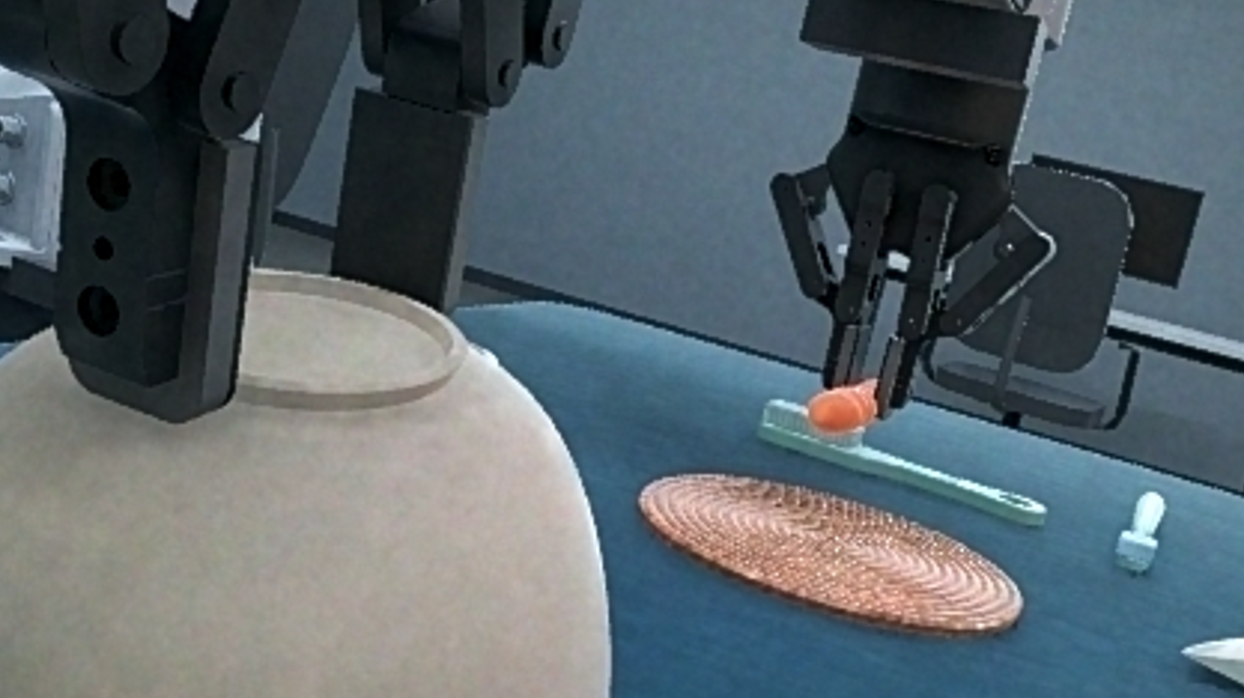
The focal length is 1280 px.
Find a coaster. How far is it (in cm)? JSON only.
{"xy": [851, 541], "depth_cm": 53.7}
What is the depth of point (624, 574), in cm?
44.5
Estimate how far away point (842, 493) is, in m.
0.648
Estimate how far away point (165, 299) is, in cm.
15.7
